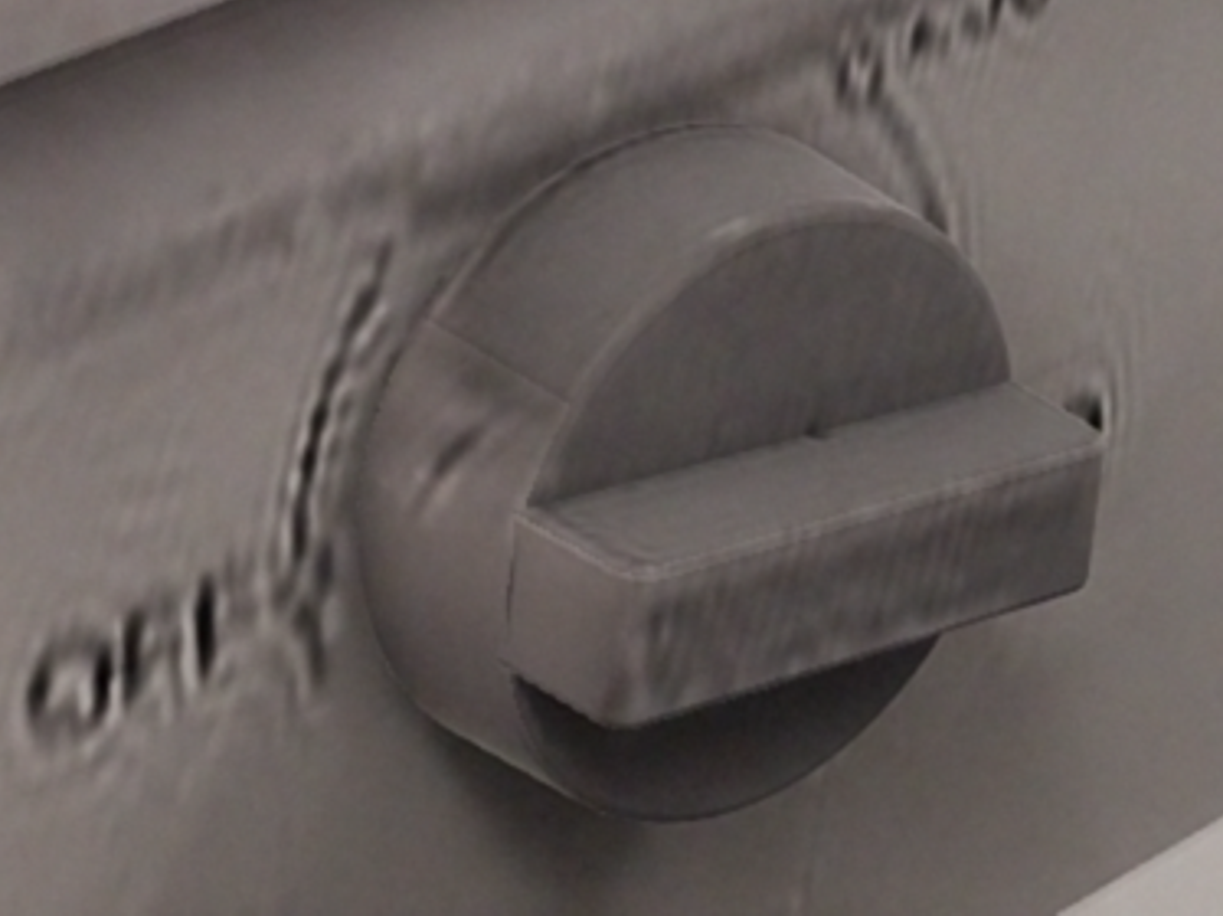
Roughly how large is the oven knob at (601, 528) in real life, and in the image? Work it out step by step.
True span: about 4.2 cm
Edge pixels: (392, 672), (977, 272)
Span in the image = sqrt((977 - 392)^2 + (672 - 272)^2) = 709 px
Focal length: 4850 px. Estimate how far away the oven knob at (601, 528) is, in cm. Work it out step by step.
Distance = focal length * true span / span in the image = 4850 * 4.2 / 709 = 28.7 cm
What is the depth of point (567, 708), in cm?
28.2
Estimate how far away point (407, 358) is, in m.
0.282
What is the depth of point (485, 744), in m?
0.288
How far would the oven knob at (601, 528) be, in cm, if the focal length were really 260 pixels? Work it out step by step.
Distance = focal length * true span / span in the image = 260 * 4.2 / 709 = 1.5 cm
